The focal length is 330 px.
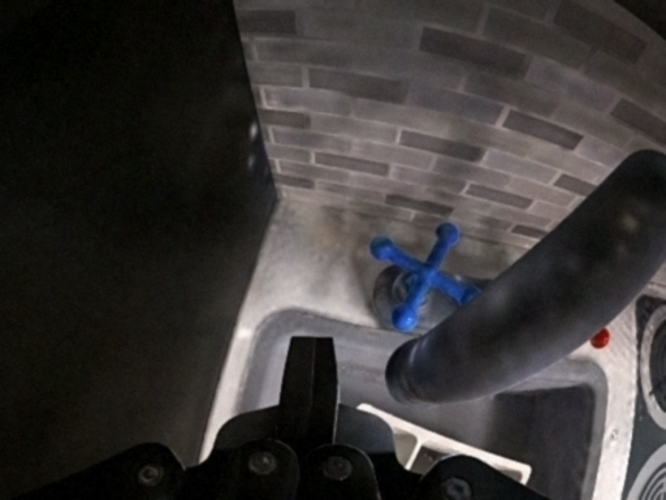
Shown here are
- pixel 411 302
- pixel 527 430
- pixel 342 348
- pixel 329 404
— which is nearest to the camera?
pixel 329 404

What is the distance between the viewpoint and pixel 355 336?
0.632 ft

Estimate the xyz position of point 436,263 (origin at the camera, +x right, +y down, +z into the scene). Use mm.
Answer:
(48, 6, 151)

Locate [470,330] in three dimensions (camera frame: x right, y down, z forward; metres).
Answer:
(0.022, 0.013, 0.050)

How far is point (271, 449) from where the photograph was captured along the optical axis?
0.158 feet

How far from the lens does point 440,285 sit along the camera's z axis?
0.15 metres

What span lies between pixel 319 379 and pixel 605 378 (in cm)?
23.6

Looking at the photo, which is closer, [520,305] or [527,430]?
[520,305]

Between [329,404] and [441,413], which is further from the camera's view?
[441,413]

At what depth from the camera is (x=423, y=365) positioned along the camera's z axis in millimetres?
62

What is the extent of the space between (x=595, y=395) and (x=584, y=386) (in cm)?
1.1

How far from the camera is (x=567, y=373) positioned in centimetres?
17.8

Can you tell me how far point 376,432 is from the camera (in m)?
0.06

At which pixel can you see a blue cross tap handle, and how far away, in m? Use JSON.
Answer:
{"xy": [423, 272], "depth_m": 0.148}

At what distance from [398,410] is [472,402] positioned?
6.4 cm

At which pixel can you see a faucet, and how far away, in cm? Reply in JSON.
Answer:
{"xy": [553, 272], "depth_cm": 4.0}

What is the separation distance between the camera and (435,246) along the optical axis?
156mm

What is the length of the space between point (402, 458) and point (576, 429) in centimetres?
13.3

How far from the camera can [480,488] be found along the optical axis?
0.04m
